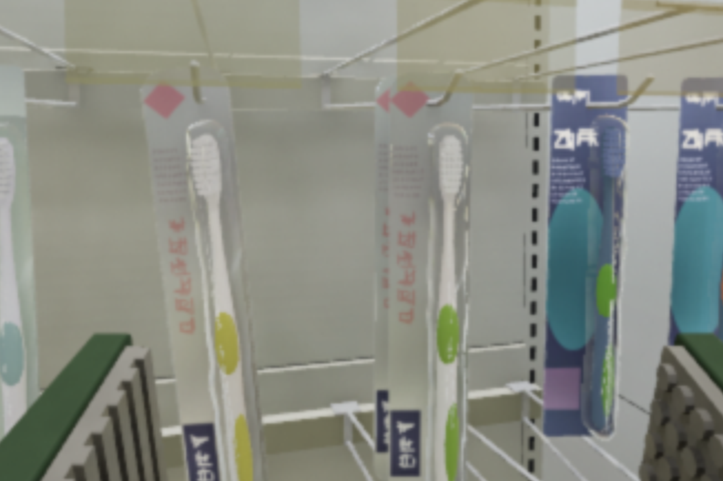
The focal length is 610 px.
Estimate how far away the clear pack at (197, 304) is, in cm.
30.5
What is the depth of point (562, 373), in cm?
37.4
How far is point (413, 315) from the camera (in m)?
0.324
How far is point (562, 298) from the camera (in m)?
0.369
